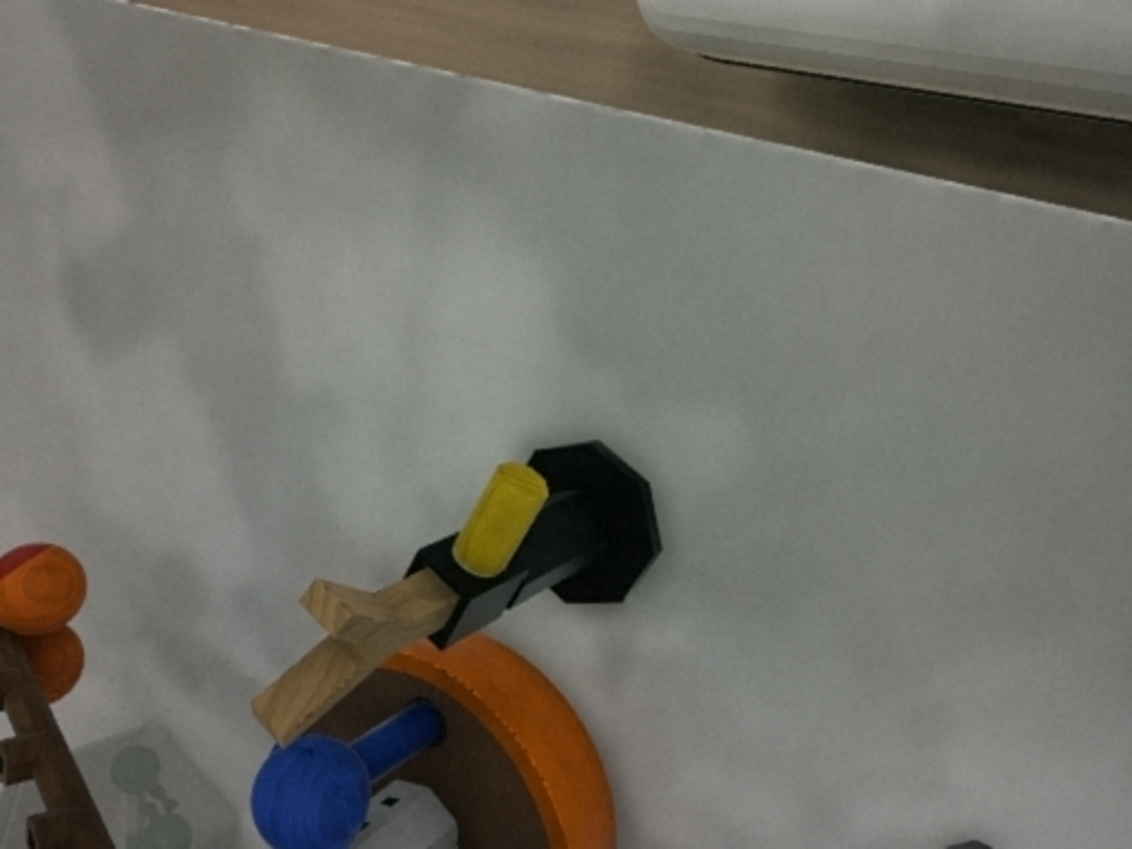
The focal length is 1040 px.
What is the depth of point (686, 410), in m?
0.312
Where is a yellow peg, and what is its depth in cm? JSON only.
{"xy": [509, 502], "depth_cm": 26.2}
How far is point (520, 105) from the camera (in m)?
0.323
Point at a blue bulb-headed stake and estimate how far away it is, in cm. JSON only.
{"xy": [328, 805], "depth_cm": 28.7}
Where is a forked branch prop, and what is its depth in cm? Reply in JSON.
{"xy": [299, 699], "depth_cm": 24.3}
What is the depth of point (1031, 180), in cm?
91.9
